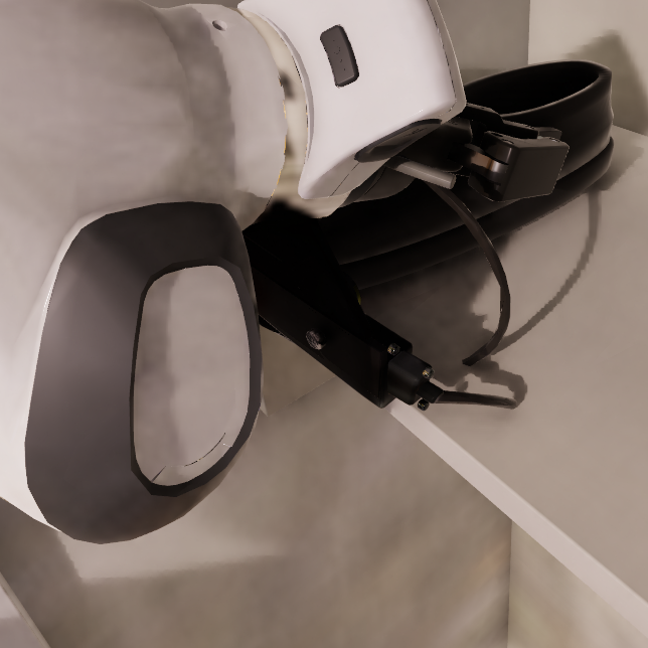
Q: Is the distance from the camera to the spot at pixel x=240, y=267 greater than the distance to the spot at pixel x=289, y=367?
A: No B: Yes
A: A
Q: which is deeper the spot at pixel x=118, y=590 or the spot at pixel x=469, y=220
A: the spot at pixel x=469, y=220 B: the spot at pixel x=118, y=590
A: B
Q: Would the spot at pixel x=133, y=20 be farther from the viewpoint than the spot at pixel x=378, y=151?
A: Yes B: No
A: B
